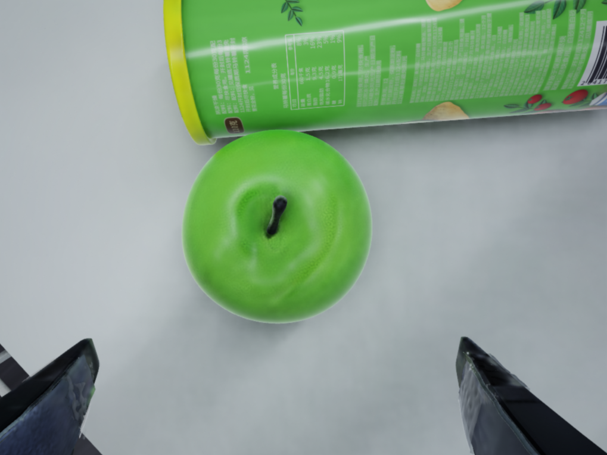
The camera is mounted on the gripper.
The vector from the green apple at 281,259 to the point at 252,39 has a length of 84 mm.
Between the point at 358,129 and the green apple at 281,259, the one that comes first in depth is the green apple at 281,259.
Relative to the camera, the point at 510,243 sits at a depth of 225 mm.
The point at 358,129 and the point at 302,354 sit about 120 mm from each other.
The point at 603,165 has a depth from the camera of 228 mm.
